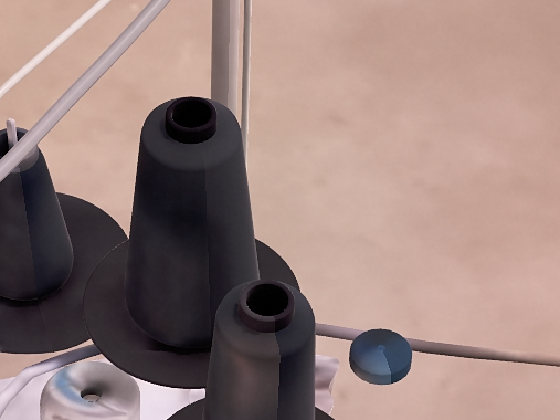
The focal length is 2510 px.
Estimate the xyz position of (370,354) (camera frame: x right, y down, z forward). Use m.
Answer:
(0.057, 0.091, 1.589)

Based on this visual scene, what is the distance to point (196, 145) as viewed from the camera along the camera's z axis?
1335 millimetres

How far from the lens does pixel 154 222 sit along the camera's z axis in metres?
1.364

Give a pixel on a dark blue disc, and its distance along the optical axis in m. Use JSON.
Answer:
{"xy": [371, 350], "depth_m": 1.590}

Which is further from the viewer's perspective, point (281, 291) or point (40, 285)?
point (40, 285)

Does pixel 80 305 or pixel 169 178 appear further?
pixel 80 305

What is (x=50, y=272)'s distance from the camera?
148.9 cm

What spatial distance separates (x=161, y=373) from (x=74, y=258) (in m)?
0.145

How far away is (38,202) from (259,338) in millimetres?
256

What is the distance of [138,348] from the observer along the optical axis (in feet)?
4.662

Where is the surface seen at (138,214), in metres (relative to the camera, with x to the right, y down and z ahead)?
(-0.077, 0.003, 1.374)

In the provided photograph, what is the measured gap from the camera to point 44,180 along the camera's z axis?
1.450 meters

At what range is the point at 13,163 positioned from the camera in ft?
4.239

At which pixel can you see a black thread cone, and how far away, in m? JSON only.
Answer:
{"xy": [187, 240], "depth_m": 1.363}

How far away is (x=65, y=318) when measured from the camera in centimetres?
149.5

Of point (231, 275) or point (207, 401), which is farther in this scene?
point (231, 275)

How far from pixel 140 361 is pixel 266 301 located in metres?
0.171

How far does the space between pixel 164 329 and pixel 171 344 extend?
0.012 metres

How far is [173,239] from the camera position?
4.475 feet
